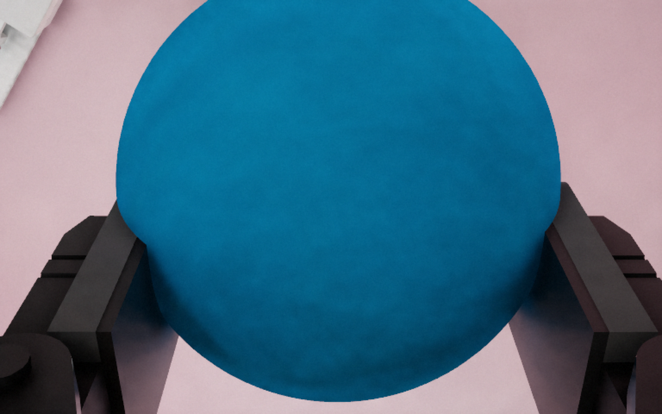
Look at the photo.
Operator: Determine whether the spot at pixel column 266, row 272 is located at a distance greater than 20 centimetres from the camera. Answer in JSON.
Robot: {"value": false}
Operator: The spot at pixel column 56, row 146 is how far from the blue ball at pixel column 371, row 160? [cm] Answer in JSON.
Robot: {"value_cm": 16.4}
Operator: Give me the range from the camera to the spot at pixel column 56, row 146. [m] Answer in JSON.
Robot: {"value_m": 0.221}
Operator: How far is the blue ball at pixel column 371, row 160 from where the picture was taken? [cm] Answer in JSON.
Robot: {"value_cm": 8.1}
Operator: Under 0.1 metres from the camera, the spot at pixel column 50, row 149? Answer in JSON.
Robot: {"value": false}
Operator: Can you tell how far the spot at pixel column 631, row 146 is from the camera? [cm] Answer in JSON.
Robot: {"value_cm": 22.0}
